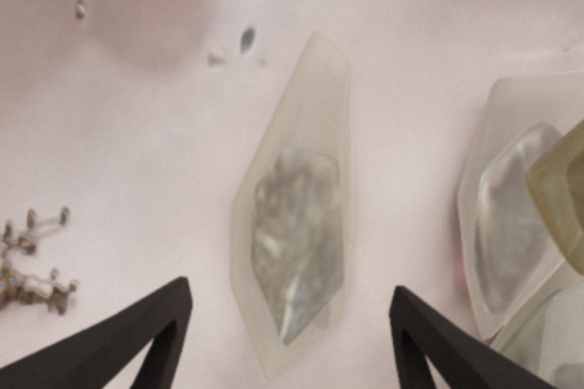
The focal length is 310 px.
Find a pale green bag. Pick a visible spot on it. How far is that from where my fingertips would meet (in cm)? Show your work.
Where the fingertips would meet: pixel (290, 295), depth ≈ 11.4 cm
Pale green bag: pixel (296, 252), depth ≈ 14.7 cm
Forward = object depth − fingertip depth = 14.7 − 11.4 = 3.3 cm
Right of the fingertips ≈ 0.2 cm
Down from the fingertips ≈ -1.3 cm
Straight-line distance = √(forward² + right² + down²) = √(3.3² + 0.2² + (-1.3)²) = 3.6 cm
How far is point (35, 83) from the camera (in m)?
0.17
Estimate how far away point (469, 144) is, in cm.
17.4
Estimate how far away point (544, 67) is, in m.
0.17
